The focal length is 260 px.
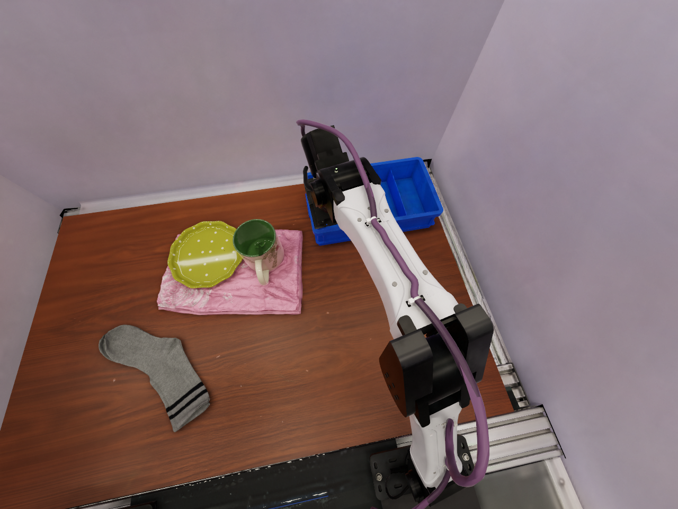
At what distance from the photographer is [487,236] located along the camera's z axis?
67.4 centimetres

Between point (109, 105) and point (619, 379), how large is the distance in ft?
3.573

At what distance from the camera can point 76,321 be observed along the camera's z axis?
0.646 meters

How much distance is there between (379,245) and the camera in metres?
0.276

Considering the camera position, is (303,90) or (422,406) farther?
(303,90)

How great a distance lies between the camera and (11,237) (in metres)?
0.669

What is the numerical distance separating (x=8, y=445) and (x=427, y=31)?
1.226 metres

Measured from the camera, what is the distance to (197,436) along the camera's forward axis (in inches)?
21.67

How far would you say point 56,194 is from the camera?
2.470 feet

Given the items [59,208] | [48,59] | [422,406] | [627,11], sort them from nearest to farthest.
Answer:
[422,406] < [627,11] < [48,59] < [59,208]

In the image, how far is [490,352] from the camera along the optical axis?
624mm

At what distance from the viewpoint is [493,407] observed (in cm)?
57.7

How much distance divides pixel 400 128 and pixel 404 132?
24 millimetres

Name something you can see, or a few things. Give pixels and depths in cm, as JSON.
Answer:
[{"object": "grey sock", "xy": [188, 393], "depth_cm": 57.6}, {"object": "mug", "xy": [241, 239], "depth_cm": 65.8}, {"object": "yellow green plate", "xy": [212, 263], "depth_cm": 69.7}]

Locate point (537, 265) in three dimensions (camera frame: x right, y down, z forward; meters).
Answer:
(0.408, 0.022, 0.534)

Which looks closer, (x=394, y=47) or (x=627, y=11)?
(x=627, y=11)

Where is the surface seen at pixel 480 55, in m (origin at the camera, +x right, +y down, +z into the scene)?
(0.327, -0.459, 0.599)

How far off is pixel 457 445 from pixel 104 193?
3.717ft
